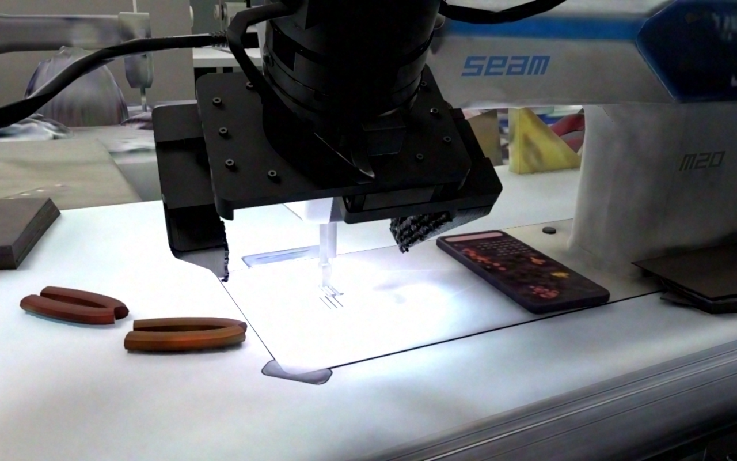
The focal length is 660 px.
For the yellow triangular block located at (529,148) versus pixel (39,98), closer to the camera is pixel (39,98).
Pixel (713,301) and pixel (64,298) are 0.479 m apart.
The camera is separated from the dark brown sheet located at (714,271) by 0.539 m.
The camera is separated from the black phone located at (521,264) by 0.566 m.
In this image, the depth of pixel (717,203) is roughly 0.584 m.
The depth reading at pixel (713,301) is 0.489 m.
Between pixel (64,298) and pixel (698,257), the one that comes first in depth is pixel (64,298).
